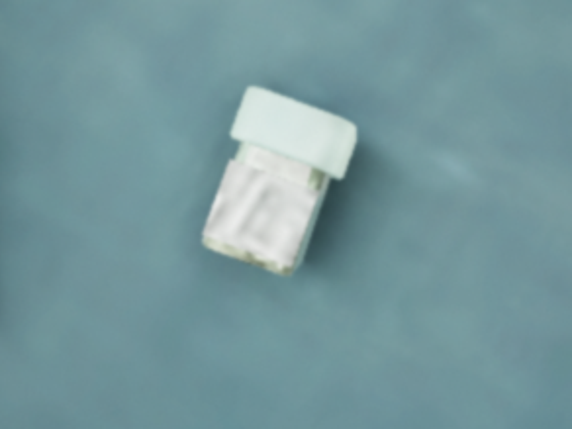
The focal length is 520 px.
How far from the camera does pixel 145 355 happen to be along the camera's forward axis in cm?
12.5

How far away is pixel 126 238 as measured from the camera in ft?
0.418

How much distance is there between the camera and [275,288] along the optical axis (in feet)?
0.402

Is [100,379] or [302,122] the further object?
[100,379]

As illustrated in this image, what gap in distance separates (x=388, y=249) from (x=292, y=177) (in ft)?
0.116

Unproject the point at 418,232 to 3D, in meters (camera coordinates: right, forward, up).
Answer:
(0.032, 0.120, -0.004)

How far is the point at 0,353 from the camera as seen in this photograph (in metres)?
0.129

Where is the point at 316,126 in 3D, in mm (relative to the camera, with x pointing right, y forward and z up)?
(6, 95, 16)

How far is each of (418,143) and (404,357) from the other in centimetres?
5.0

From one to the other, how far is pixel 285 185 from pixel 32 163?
0.222ft

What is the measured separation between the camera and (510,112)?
119 millimetres

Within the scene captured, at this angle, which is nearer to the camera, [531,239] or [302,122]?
[302,122]

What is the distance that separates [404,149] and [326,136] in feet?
0.112

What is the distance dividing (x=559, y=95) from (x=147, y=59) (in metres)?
0.100

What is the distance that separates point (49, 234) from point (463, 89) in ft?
0.337

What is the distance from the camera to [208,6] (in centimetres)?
12.9

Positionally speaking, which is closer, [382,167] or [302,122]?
[302,122]

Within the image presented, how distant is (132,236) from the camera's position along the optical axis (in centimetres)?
12.7

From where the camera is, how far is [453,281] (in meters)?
0.118

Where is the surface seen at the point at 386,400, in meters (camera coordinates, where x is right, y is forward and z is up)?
(0.024, 0.118, -0.042)

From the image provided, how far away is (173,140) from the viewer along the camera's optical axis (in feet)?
0.419
